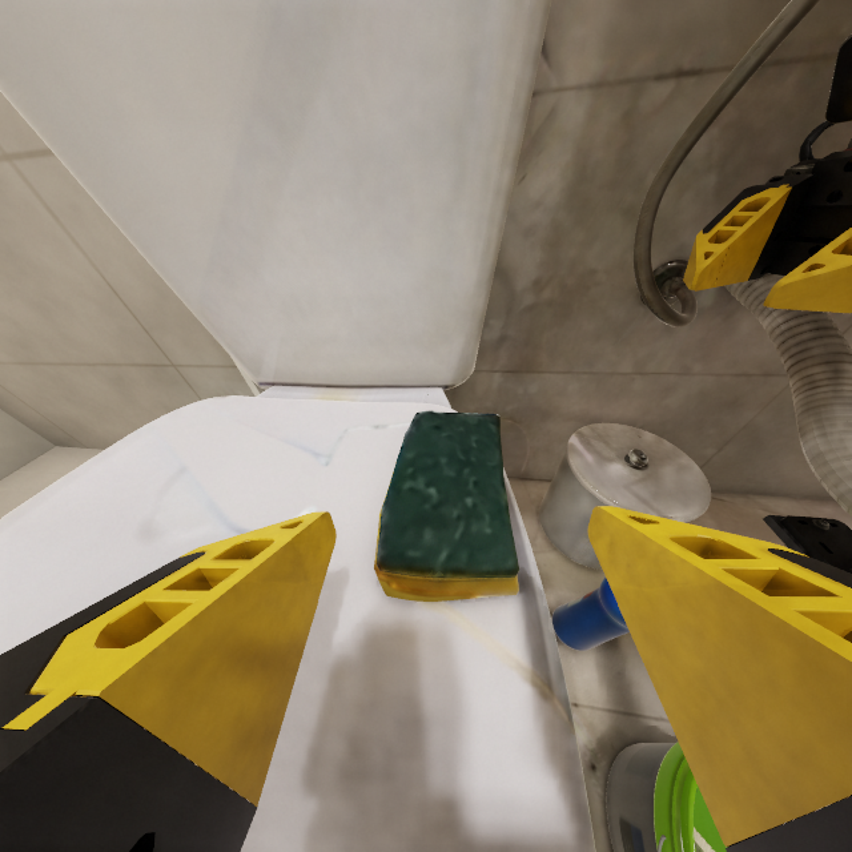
From the hand's current position, pixel (x=211, y=238) is to the left.
Relative to the jaws, the side-to-side position of the flexible water supply hose near (x=740, y=72) is 20.5 cm right.
The gripper, to aim squarely at pixel (x=466, y=538), must move in the image down.
The separation between the fingertips and pixel (x=268, y=77) measures 26.6 cm.
To point right at the flexible water supply hose near (x=740, y=72), the image-frame shift for the gripper is up.
The left/right gap between the gripper fingers and pixel (x=466, y=538) measures 0.7 cm right.
